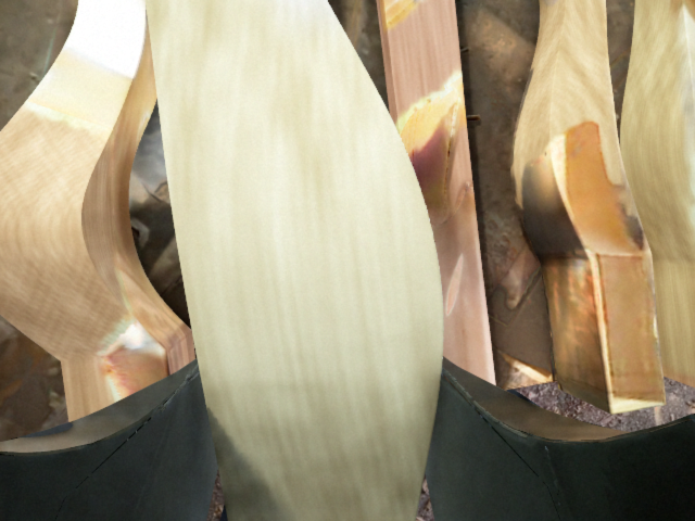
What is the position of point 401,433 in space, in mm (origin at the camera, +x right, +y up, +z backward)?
(14, -47, -109)

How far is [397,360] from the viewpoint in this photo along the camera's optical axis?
102mm

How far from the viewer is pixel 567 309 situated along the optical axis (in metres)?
0.298

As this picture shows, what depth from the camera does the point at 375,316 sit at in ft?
0.326

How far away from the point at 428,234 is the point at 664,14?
1.081 feet

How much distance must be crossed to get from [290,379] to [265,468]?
0.093 ft

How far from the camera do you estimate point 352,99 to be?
10.1cm

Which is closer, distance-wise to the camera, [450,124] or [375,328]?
[375,328]

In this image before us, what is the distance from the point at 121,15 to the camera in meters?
0.247

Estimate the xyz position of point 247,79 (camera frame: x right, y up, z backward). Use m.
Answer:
(-0.025, 0.046, -0.102)

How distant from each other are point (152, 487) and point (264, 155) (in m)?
0.076

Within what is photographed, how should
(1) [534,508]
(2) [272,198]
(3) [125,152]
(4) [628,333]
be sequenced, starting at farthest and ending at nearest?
1. (4) [628,333]
2. (3) [125,152]
3. (2) [272,198]
4. (1) [534,508]

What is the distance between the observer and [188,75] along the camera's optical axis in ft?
0.336

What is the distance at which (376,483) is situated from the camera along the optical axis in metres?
0.115

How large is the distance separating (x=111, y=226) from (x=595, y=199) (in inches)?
11.48

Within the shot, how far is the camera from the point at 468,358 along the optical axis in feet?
0.970

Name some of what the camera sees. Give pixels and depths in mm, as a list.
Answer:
- curved wooden furniture leg [611, 272]: 268 mm

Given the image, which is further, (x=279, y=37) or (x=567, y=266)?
(x=567, y=266)
